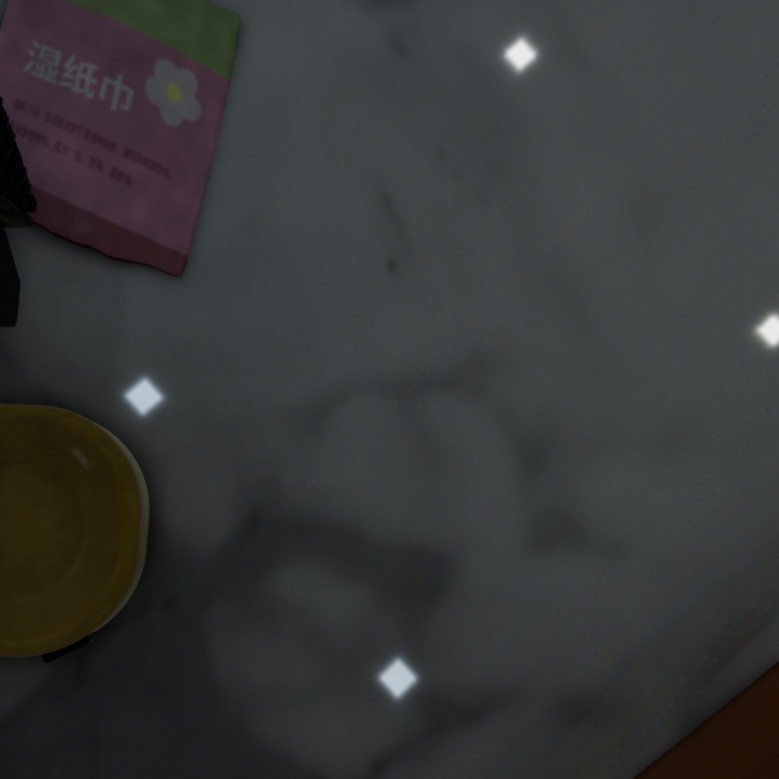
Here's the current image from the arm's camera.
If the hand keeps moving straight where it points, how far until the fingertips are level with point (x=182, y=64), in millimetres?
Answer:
14 mm.
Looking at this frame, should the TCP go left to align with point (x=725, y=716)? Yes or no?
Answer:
No.
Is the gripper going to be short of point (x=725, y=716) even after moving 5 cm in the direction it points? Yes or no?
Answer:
No.
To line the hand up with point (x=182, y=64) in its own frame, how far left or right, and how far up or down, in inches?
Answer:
Right by 1 in; up by 4 in.
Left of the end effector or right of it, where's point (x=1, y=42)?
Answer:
Left.
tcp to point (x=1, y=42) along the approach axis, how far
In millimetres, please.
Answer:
7 mm.
